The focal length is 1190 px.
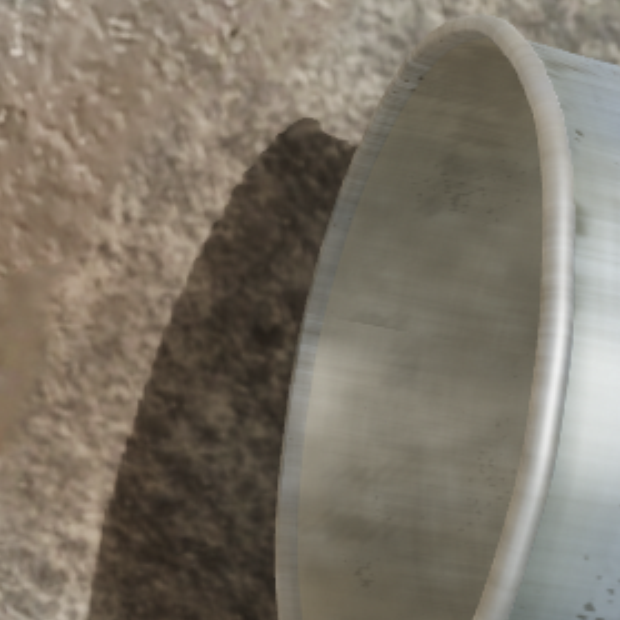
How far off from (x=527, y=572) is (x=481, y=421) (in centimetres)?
24.8

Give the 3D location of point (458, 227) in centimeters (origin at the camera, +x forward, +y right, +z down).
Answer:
(52.1, 6.3, -3.6)

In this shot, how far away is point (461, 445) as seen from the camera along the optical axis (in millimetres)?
545

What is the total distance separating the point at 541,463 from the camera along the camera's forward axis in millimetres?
291

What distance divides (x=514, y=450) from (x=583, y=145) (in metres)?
0.251

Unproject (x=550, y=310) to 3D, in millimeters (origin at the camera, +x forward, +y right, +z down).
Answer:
(296, 57, 0)

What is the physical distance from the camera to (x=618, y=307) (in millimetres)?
306

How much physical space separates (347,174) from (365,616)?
0.591ft

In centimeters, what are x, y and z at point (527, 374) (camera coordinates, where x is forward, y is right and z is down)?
(55.2, 9.6, 2.8)

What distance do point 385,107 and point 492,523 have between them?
190 millimetres

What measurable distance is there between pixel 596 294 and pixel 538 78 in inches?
2.55

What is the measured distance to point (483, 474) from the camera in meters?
0.544

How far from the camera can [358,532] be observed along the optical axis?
20.36 inches

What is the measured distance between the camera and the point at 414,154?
49.4 centimetres

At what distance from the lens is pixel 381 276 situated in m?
0.529

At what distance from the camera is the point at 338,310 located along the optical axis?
20.91 inches

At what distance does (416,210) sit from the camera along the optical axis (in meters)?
0.515
